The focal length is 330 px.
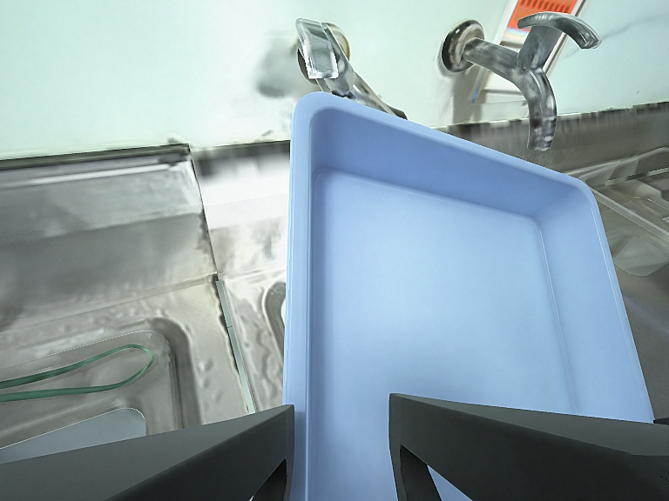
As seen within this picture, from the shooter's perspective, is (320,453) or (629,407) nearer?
(320,453)

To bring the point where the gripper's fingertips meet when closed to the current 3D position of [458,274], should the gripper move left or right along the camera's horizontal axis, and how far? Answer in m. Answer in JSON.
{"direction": "right", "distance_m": 0.065}

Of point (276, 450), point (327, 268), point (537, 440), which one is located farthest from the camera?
point (327, 268)

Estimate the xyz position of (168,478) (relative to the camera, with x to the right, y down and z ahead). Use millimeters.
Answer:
(-13, 18, 27)

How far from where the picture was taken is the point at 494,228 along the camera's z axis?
0.673 ft

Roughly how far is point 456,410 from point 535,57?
1.011 ft

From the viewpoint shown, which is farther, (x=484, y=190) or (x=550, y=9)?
(x=550, y=9)

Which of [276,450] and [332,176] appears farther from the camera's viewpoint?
[332,176]

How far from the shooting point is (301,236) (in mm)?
114

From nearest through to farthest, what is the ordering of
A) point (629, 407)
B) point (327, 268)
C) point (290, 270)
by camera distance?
point (290, 270)
point (327, 268)
point (629, 407)

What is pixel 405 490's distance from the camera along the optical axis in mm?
70

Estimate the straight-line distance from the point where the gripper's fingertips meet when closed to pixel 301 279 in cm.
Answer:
4.4

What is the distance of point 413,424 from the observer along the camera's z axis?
0.064 metres

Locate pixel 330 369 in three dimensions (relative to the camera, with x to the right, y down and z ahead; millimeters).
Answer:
(-2, 48, 136)

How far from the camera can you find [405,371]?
150 mm

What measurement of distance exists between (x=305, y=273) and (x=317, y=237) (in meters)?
0.041

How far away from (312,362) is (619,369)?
0.571 feet

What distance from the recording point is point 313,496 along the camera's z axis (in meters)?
0.120

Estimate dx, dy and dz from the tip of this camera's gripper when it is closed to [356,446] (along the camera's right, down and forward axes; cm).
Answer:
(0.7, 3.1, 4.2)

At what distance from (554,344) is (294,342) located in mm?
176

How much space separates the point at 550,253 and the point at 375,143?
146 mm

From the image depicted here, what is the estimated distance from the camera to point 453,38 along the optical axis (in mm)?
305

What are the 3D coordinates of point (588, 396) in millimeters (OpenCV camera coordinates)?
(144, 83, 190)

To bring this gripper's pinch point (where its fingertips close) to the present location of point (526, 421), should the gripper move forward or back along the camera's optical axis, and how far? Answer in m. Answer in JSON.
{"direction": "back", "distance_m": 0.055}

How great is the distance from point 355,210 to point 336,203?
0.035ft

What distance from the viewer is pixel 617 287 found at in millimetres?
193

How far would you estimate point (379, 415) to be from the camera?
13.9 cm
